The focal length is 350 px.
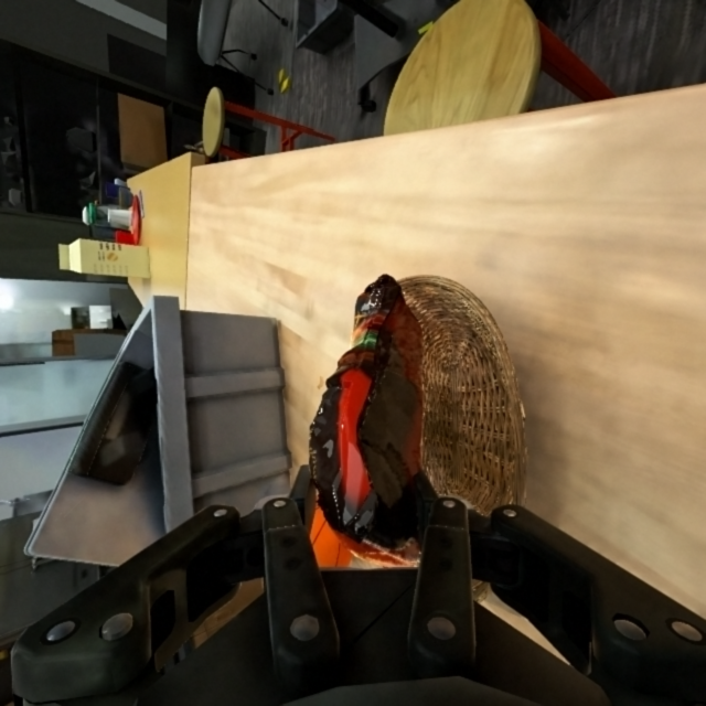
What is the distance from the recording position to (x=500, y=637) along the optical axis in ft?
0.228

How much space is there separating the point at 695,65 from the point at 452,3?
81.2cm

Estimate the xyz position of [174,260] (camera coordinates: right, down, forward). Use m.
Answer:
(-0.551, -0.285, 1.078)

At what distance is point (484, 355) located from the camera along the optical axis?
260 mm

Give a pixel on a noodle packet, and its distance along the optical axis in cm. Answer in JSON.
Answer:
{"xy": [380, 506], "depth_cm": 12.5}

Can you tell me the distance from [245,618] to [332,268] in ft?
1.220

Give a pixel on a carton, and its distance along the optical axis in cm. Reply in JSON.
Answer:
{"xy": [106, 254], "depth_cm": 137.8}

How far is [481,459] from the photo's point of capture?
256mm

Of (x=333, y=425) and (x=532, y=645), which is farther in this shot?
(x=333, y=425)

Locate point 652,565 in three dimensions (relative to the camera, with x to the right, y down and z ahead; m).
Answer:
(0.160, 0.113, 0.186)

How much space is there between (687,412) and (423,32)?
173.4cm

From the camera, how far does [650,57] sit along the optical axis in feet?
3.104

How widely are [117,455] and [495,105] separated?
0.727 metres

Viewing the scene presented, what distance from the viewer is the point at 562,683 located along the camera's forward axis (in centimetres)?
6.0

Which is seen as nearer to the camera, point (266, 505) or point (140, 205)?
point (266, 505)

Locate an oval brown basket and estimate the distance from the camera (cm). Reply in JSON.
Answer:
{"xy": [439, 301], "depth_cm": 24.8}

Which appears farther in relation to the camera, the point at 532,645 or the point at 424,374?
the point at 424,374

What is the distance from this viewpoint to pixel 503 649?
67 mm

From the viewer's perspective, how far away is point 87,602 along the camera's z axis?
0.075 meters

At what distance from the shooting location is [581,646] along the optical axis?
8.6 centimetres
